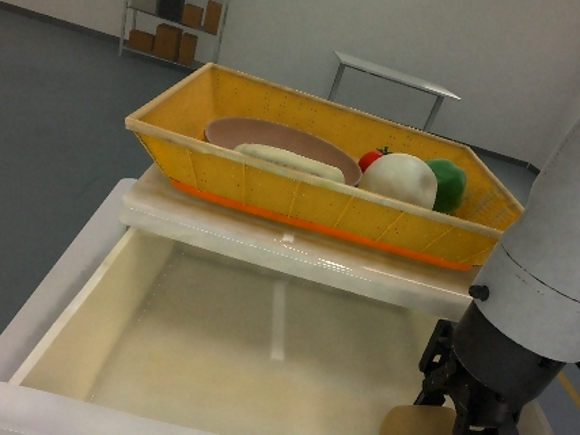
What is the true 3D distance from the pale bread loaf seen at (287, 161) to the spot at pixel (151, 354), in mm?
=> 240
What is the true 3D distance from the spot at pixel (307, 341) to the spot at pixel (366, 267), in mm?
=> 153
What is the true 3D distance from the spot at pixel (194, 244) to the spot at pixel (406, 188), in mm?
=> 216
What is the true 3D distance from the spot at pixel (366, 204) to the spot at pixel (291, 212), in mm?
=> 76
